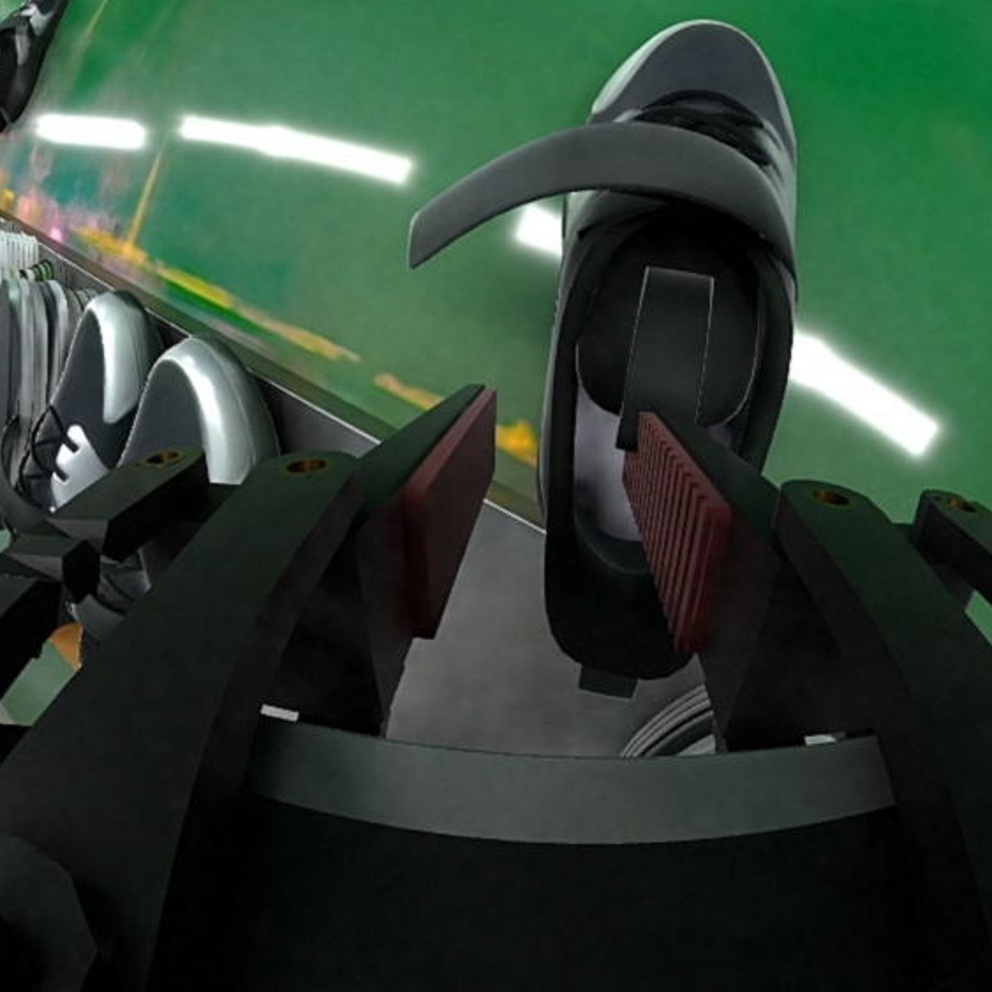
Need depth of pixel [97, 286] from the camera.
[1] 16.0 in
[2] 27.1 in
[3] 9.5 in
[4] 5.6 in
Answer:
[3] 9.5 in
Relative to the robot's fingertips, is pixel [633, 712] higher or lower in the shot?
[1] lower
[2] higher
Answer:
[1] lower
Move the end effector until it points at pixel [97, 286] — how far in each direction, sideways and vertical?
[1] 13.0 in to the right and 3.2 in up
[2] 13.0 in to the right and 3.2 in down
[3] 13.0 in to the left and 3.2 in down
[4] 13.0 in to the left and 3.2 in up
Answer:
[4] 13.0 in to the left and 3.2 in up
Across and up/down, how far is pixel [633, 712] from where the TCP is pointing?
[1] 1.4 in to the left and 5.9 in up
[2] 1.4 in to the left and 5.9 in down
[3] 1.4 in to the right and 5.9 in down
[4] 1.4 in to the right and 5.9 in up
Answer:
[3] 1.4 in to the right and 5.9 in down
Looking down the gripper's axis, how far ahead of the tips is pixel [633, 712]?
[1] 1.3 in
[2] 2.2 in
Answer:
[2] 2.2 in
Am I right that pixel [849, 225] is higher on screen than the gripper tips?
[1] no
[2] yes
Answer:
[2] yes
